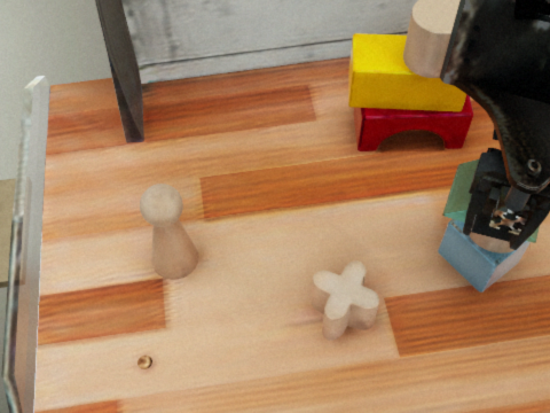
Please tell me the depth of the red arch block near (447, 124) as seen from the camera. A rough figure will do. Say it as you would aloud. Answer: Thirty-eight centimetres.
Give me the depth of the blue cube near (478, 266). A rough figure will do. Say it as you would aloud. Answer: Thirty-three centimetres.
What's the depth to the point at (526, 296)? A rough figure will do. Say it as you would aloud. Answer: Thirty-four centimetres.
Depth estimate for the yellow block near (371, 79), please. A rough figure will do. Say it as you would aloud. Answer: Thirty-five centimetres.
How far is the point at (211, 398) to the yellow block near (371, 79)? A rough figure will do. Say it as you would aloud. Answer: Eighteen centimetres.
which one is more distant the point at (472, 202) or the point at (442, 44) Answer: The point at (442, 44).
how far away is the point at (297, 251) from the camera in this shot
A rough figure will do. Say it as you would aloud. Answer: Thirty-six centimetres.
